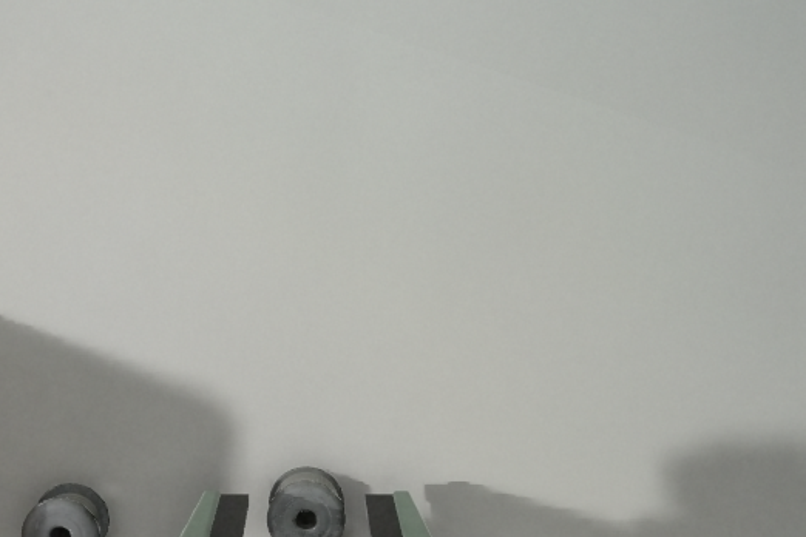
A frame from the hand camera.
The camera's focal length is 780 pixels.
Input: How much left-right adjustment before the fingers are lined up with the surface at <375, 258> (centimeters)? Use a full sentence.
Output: To be in line with the surface at <375, 258>, the fingertips should slide 2.0 centimeters to the right.
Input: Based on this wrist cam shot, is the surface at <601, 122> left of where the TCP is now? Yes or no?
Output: no
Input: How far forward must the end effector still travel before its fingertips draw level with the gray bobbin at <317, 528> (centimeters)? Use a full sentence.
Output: The fingertips would draw level with the gray bobbin at <317, 528> after a forward move of 0.8 centimeters.
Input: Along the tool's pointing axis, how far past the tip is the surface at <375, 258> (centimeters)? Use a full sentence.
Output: Depth-wise, along the approach, the surface at <375, 258> lies in front of the fingers by 2.1 centimeters.
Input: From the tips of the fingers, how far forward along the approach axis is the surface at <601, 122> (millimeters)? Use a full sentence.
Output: Measured along the approach axis, the fingertips are short of the surface at <601, 122> by 22 millimeters.
